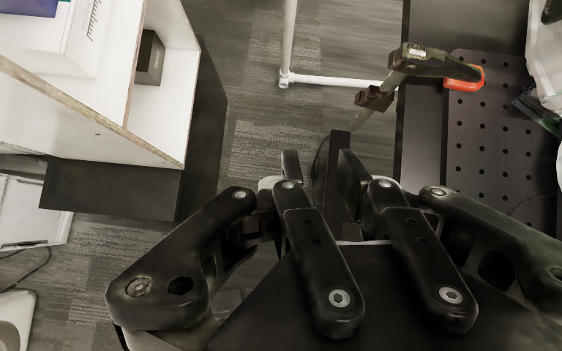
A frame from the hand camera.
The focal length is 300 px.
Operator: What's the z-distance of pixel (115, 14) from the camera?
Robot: Around 450 mm
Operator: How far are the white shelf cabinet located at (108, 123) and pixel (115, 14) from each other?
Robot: Around 181 mm
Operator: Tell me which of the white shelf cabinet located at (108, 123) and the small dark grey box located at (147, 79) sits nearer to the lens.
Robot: The white shelf cabinet
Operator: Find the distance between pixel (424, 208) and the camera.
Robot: Around 116 mm
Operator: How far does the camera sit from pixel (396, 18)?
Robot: Around 1344 mm
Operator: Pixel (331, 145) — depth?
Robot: Around 1135 mm
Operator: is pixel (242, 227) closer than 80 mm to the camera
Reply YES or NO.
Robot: NO
